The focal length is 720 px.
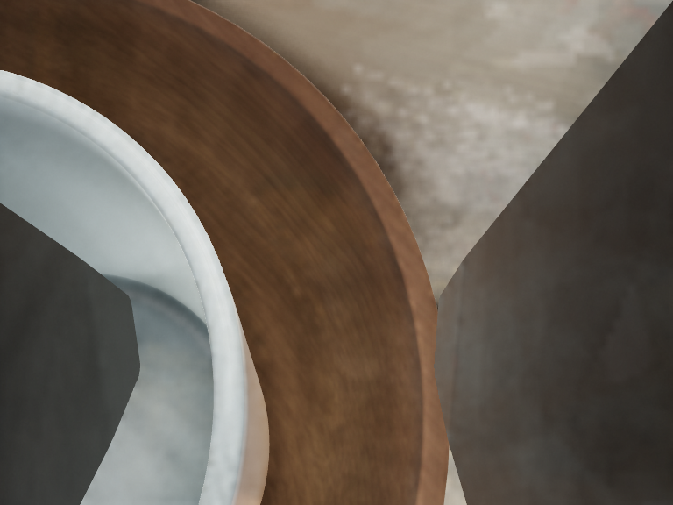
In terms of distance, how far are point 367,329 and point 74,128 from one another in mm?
76

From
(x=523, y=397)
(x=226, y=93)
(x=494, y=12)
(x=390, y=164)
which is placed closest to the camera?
(x=523, y=397)

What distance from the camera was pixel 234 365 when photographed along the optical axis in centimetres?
8.1

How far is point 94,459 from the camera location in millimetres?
80

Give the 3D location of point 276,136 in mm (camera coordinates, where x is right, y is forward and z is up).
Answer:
(-13, 155, 25)

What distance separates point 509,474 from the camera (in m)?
0.060

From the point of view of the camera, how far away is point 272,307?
17.2 centimetres

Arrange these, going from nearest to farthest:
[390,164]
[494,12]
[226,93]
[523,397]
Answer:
[523,397]
[494,12]
[226,93]
[390,164]

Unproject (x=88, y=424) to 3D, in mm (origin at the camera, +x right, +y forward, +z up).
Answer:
(-27, 78, -18)

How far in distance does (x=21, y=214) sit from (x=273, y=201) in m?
0.055

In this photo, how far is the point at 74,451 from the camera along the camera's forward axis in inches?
2.92

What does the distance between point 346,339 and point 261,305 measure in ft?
0.090

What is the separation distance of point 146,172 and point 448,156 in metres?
0.104

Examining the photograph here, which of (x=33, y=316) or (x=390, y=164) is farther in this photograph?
(x=390, y=164)

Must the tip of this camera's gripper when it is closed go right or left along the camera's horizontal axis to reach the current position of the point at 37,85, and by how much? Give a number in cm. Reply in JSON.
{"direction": "left", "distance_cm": 3.1}

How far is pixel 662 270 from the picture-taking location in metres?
0.034

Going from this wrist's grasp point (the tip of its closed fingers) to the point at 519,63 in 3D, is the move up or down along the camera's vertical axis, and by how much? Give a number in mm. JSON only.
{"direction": "up", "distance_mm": 49}

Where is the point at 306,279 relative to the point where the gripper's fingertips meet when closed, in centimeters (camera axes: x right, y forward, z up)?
(0.0, 7.1, 0.4)

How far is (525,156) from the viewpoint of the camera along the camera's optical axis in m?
0.173

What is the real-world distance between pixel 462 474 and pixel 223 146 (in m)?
0.109

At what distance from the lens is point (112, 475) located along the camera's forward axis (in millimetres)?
150

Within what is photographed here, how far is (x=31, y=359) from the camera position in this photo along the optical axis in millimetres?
64

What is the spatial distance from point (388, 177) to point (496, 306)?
0.398 ft

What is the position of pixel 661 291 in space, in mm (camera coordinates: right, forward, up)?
(15, 34, -2)

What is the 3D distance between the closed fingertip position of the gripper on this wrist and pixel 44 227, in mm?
67

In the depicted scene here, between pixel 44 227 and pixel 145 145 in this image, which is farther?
pixel 145 145
